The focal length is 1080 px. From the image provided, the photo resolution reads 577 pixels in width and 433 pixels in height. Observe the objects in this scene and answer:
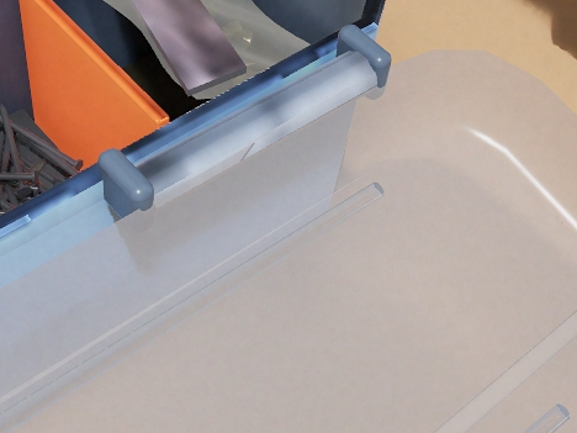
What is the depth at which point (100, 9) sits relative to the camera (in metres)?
0.210

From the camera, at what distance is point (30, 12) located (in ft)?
0.632

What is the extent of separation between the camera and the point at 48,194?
16.0 cm

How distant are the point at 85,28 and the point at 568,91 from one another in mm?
121

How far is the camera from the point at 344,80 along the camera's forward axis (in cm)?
17.8

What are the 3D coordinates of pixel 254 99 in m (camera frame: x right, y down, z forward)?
(-0.006, -0.019, 0.179)

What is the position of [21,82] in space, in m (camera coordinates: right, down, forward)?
(-0.052, -0.026, 0.209)

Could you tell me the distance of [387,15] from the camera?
27.8cm

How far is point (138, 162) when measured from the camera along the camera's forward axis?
6.58 inches

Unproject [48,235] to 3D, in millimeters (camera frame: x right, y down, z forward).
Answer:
(-36, 3, 164)

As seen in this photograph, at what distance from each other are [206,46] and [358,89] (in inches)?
1.05

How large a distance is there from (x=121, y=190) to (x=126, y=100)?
0.078ft

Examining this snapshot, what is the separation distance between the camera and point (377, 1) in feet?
0.638

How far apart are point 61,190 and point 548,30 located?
0.528ft

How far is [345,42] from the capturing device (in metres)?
0.184

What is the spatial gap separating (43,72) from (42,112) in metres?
0.013

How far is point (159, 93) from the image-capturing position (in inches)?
8.77
